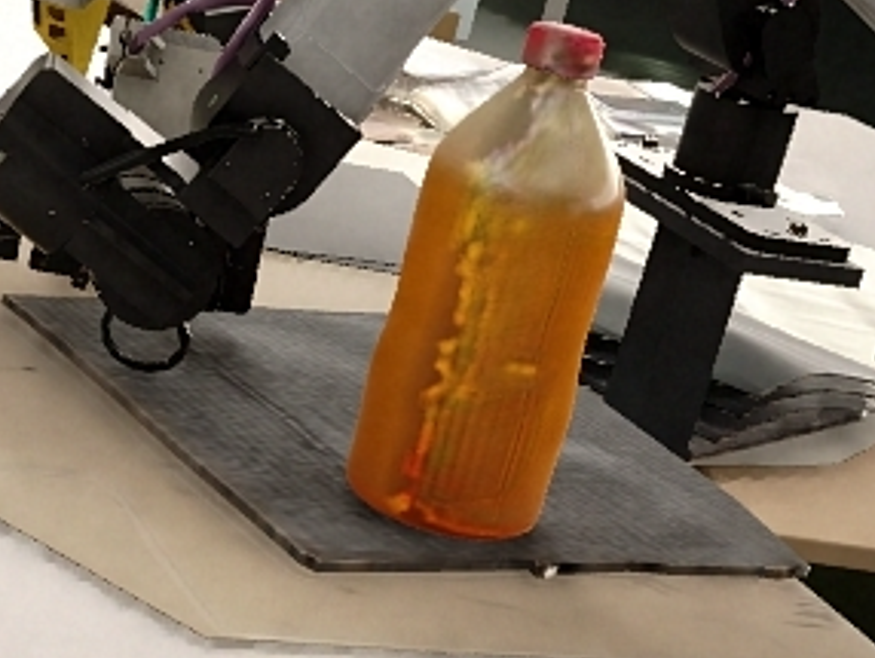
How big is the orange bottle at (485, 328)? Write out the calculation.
Actual span ≈ 20.0 cm
Edge pixels: (433, 531), (552, 74)
Span in pixels = √((552 − 433)² + (531 − 74)²) = 472 px
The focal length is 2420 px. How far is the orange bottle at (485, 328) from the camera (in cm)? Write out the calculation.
Depth = focal length × actual span / span in pixels = 2420 × 20.0 / 472 = 102.5 cm
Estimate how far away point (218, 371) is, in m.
1.21
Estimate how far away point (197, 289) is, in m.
1.10
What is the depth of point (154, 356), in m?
1.21
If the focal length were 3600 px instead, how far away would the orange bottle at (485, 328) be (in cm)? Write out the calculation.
Depth = focal length × actual span / span in pixels = 3600 × 20.0 / 472 = 152.5 cm
